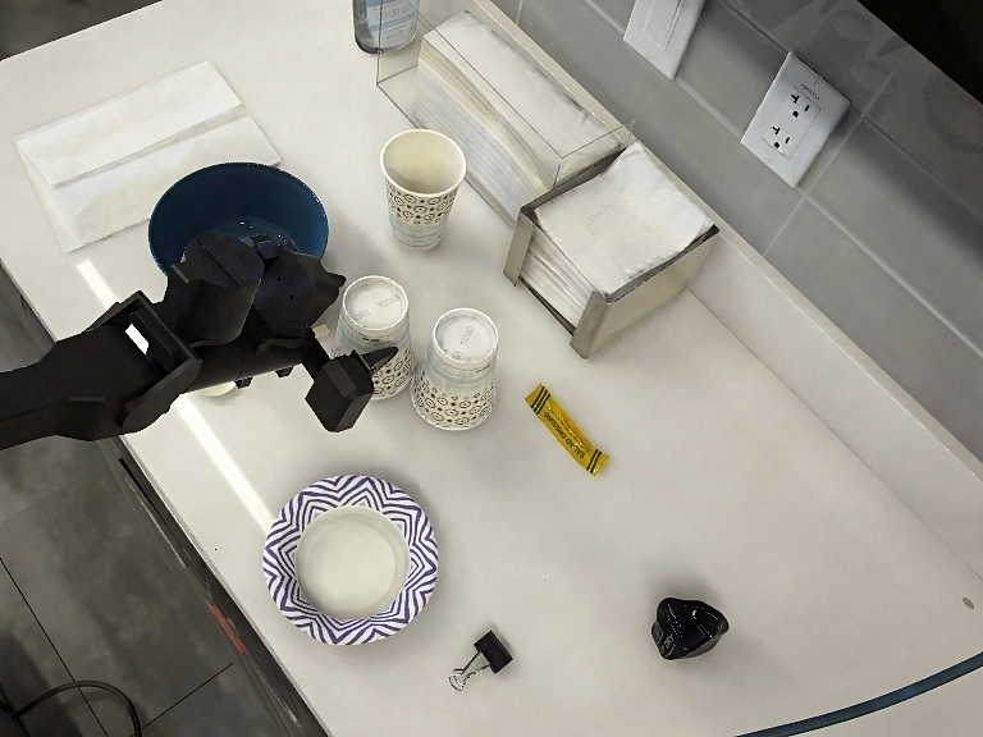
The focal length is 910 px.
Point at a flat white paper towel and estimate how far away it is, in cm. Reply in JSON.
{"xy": [74, 161], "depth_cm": 100.5}
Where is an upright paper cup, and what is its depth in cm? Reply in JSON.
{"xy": [414, 154], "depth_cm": 97.7}
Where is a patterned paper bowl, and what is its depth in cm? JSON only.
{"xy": [348, 558], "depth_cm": 83.8}
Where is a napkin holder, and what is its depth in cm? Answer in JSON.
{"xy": [622, 316], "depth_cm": 94.6}
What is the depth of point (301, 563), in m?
0.831
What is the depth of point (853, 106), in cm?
77.4
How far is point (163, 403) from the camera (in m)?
0.668
